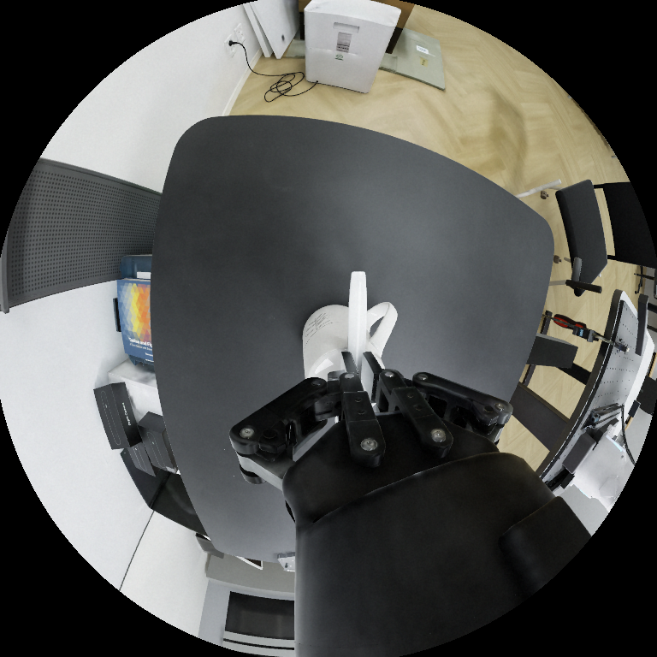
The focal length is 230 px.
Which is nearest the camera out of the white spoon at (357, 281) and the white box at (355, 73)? Pretty sure it's the white spoon.
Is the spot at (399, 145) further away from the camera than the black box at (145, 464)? no
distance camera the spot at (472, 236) About 0.279 m from the camera.
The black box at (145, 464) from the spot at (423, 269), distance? Close to 1.008 m.
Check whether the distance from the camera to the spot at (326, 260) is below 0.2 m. no
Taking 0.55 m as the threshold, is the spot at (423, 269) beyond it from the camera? no
